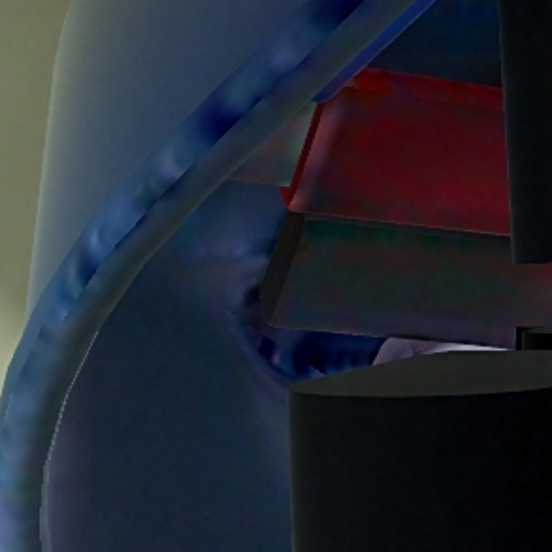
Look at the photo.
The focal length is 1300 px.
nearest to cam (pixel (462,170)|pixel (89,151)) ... pixel (89,151)
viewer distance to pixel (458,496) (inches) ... 1.8
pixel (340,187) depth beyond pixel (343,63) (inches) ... 2.9
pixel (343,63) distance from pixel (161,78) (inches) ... 0.8
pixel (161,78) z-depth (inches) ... 3.8
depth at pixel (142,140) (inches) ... 3.7
